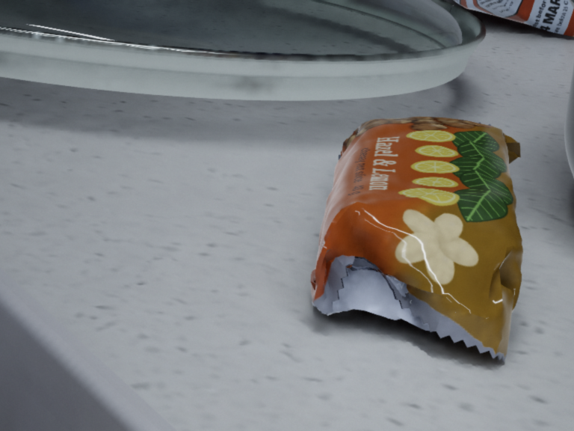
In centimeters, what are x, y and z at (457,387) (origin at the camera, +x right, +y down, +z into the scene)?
(3.1, 3.2, 22.9)

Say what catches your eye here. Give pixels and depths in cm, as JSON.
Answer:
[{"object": "orange snack bar", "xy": [460, 265], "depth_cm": 24.0}]

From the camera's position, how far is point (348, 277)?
24.3 centimetres

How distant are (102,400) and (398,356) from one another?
60 millimetres

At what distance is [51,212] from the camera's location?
292mm

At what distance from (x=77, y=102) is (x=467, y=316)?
0.634 ft

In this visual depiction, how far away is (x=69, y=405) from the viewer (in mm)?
222

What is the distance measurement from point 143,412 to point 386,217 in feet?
0.213

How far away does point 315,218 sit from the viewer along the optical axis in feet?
1.023

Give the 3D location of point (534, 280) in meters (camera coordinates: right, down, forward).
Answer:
(0.057, 0.015, 0.289)

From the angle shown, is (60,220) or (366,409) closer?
(366,409)

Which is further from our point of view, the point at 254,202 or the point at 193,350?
the point at 254,202

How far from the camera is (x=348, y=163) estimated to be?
11.49 inches

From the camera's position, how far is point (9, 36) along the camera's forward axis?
1.116 feet

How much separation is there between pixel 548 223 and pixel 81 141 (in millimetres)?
130

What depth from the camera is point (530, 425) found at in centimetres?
21.8

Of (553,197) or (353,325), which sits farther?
(553,197)

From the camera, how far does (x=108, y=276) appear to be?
259mm
